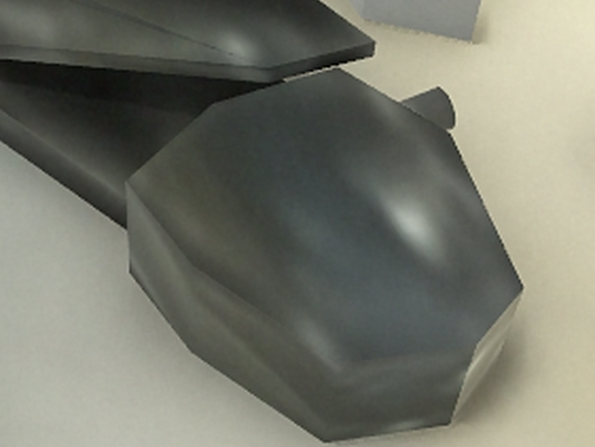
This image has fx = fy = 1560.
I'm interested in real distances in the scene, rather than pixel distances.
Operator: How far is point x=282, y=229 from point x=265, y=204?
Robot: 0.4 cm
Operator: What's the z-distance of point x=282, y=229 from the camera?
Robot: 18.4 cm
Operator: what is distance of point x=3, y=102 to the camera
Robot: 20.8 cm
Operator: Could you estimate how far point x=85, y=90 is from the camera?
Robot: 21.0 cm
